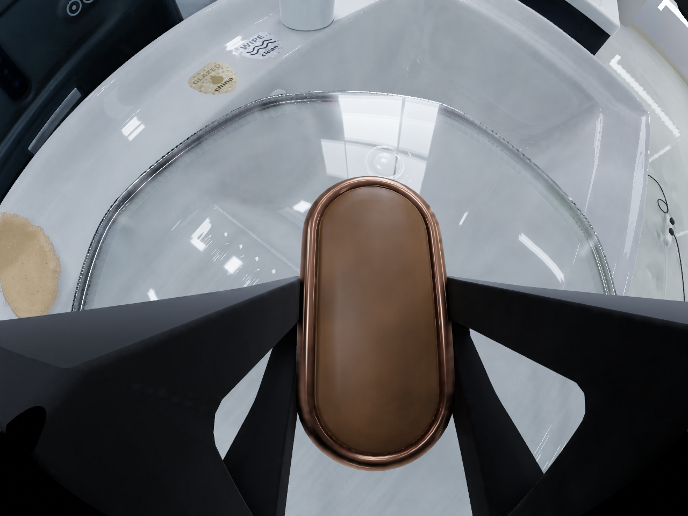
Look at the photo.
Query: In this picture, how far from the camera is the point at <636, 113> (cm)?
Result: 27.0
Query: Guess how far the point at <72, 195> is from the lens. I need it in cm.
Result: 19.0
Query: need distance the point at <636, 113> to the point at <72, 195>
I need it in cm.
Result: 64.1
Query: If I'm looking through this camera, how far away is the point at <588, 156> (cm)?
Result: 26.7
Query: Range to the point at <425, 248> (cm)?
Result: 7.8
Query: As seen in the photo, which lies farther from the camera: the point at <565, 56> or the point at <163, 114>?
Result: point at <565, 56>
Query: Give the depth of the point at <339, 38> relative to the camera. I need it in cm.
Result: 27.4
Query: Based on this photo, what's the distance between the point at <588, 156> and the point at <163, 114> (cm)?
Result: 42.3
